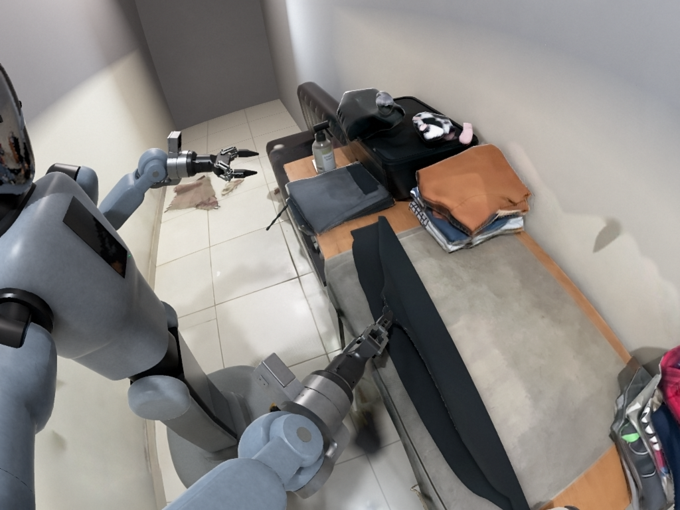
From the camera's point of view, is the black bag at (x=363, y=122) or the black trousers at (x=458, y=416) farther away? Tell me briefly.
The black bag is further.
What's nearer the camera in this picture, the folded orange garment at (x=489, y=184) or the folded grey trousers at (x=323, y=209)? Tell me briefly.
It's the folded orange garment.
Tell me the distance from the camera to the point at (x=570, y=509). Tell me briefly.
Looks like 24.1 cm.
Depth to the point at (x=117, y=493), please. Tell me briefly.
77.5 cm, roughly.
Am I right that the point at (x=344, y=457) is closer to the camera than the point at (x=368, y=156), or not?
no
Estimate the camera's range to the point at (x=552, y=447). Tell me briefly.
Roughly 36.9 cm.
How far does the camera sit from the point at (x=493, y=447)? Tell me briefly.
Around 39.0 cm.
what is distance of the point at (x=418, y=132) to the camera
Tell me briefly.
The point at (x=418, y=132) sits about 72.1 cm away.
